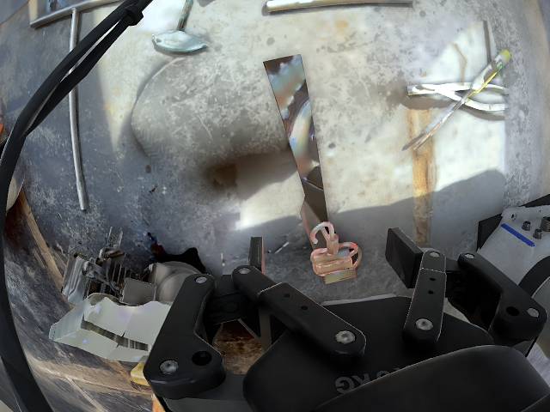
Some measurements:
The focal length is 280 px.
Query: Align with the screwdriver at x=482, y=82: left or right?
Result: Right
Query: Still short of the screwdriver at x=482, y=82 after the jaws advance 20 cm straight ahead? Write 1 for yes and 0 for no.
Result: 0
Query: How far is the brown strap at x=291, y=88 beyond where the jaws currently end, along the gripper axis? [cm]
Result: 17.9 cm
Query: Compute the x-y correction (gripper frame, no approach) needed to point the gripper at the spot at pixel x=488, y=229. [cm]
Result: 31.9 cm to the right, then 7.3 cm down
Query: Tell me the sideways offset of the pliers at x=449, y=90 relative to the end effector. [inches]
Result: 7.7 in to the right
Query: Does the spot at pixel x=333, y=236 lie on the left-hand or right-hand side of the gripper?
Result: Right
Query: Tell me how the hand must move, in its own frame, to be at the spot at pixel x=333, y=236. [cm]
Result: 4.5 cm to the right, then 6.8 cm down, then 15.8 cm forward
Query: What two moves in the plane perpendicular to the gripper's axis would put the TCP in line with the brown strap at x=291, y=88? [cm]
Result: 0.9 cm to the left, then 11.1 cm up
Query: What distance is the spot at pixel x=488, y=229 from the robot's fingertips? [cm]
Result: 36.7 cm
